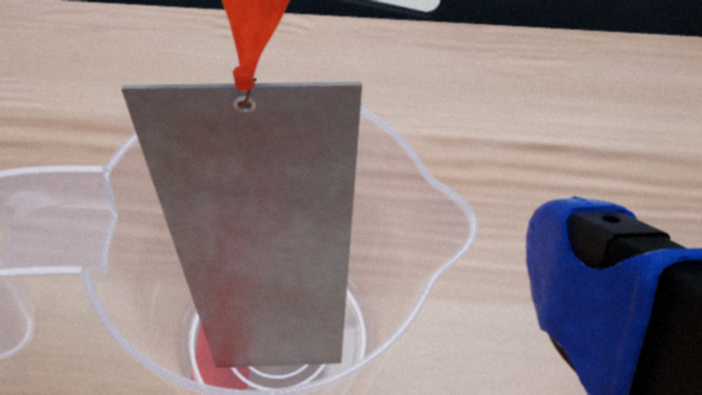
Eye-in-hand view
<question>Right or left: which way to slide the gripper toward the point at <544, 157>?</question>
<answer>Should be right.</answer>
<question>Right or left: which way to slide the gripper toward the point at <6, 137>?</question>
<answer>Should be left.</answer>
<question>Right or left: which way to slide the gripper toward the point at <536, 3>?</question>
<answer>Should be right.</answer>
